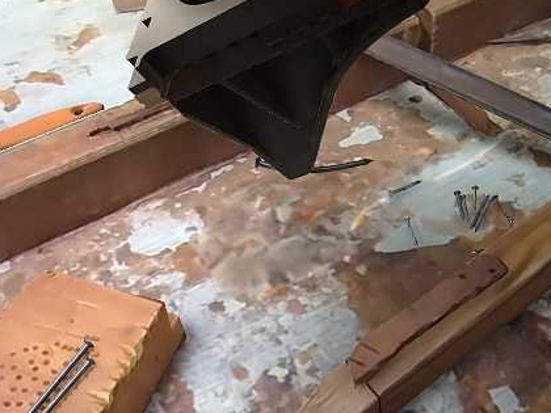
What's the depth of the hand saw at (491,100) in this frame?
41.8 centimeters
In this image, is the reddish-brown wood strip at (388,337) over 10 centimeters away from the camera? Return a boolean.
True
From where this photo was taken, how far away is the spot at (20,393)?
30.6 centimeters
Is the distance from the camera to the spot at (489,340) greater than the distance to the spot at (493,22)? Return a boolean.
False
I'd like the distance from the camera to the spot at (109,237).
41.5 centimeters
